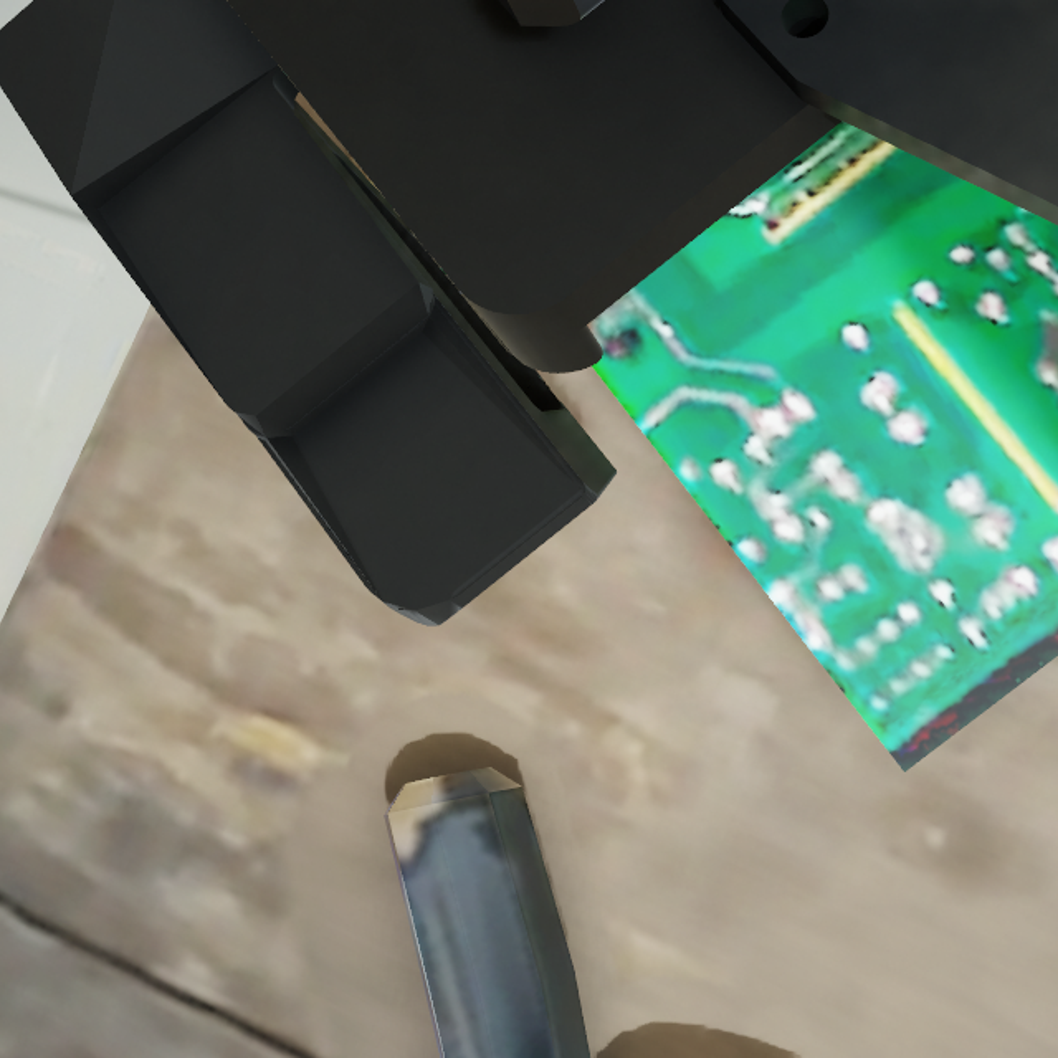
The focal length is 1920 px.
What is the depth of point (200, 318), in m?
0.168
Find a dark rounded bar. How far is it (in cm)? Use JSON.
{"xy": [486, 880], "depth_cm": 25.0}
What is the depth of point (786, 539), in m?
0.230
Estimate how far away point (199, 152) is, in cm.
17.2
